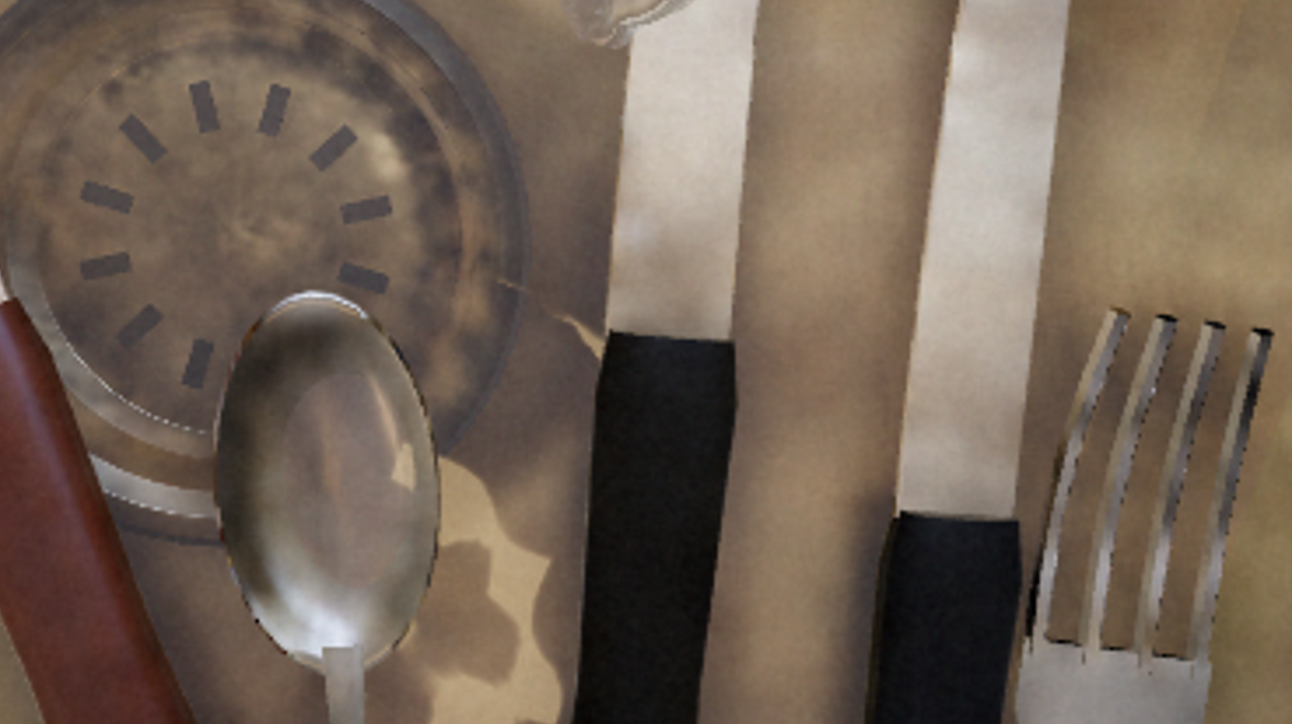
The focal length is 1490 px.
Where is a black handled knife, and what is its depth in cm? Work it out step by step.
Location: (674, 138)
Edges: (591, 444), (731, 457)
Apparent size = √((731 − 591)² + (457 − 444)²) = 141 px
Physical size ≈ 1.5 cm
Distance from the camera = focal length × physical size ÷ apparent size = 1490 × 1.5 ÷ 141 = 15.9 cm
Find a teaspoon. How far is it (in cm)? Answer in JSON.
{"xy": [246, 505], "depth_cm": 16.9}
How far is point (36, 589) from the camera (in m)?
0.163
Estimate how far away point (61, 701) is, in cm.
16.4
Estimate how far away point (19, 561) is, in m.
0.163
